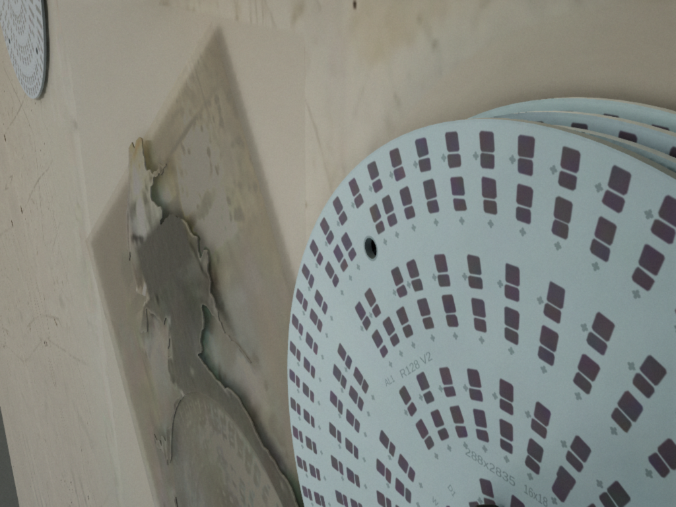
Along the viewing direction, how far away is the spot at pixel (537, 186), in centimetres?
Maybe 8.7 centimetres.
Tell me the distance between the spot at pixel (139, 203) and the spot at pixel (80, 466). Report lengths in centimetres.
Somewhere around 32.8 centimetres.
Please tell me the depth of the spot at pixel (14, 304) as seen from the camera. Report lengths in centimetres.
The depth is 68.8 centimetres.
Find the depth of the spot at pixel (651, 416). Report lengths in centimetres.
I'd say 7.9 centimetres.
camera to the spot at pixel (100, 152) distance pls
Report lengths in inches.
12.7 inches or so.
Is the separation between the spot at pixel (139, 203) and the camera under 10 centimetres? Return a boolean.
False
